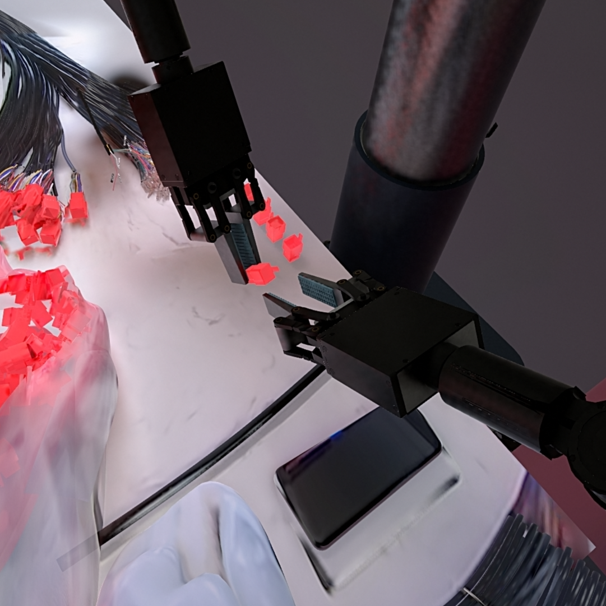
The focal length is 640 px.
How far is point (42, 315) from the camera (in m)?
0.662
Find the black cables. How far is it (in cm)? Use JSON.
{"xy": [550, 596], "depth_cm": 56.5}
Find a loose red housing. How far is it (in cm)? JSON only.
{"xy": [262, 277], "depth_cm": 67.1}
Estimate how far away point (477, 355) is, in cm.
44.5
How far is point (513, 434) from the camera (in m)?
0.407
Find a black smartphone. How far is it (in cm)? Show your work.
Location: (395, 453)
Edge pixels: (293, 513), (432, 428)
Size in the image = sqrt((432 - 293)^2 + (513 - 428)^2) = 163 px
Physical size: about 16.6 cm
Depth = focal length * physical size / size in the image = 640 * 16.6 / 163 = 65.2 cm
